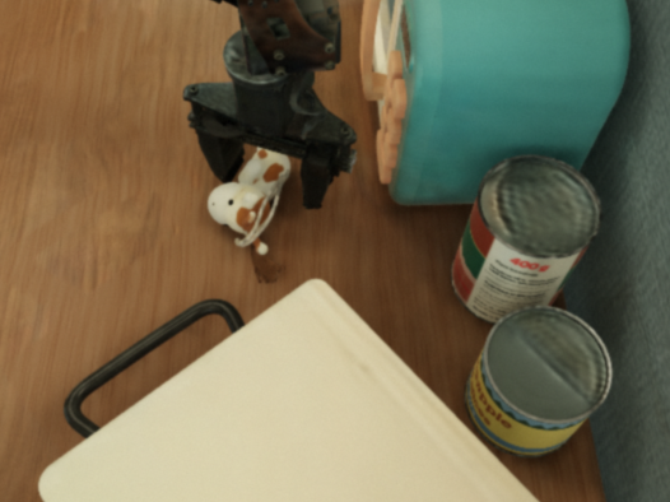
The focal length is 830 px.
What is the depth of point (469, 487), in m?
0.328
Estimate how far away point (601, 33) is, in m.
0.399
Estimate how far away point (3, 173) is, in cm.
52.0
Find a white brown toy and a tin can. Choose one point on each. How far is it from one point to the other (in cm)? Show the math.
White brown toy: pixel (235, 205), depth ~ 48.2 cm
Tin can: pixel (535, 415), depth ~ 39.6 cm
Gap in the image plane ~ 18.7 cm
Depth gap = 48.2 - 39.6 = 8.6 cm
Total distance = sqrt(gap in the image plane**2 + depth gap**2) = sqrt(18.7**2 + 8.6**2) = 20.6 cm
